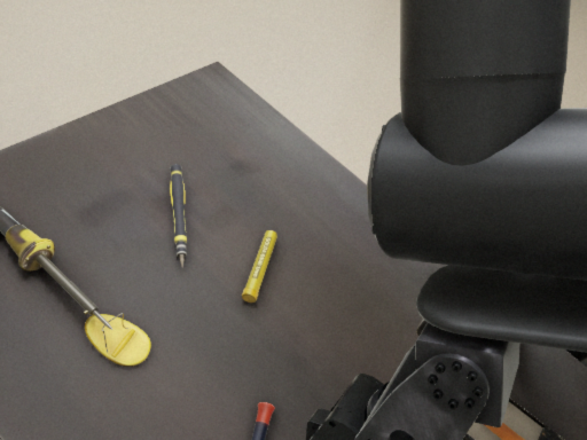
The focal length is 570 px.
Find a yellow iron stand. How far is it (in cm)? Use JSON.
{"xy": [110, 343], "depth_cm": 53.8}
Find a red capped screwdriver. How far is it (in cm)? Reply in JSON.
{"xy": [263, 421], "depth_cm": 51.6}
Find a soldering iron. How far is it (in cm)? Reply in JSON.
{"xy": [23, 237], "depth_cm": 55.6}
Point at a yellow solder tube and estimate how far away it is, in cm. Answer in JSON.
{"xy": [269, 236], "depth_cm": 64.5}
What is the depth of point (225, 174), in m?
0.707
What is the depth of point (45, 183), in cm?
63.8
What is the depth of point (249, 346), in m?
0.573
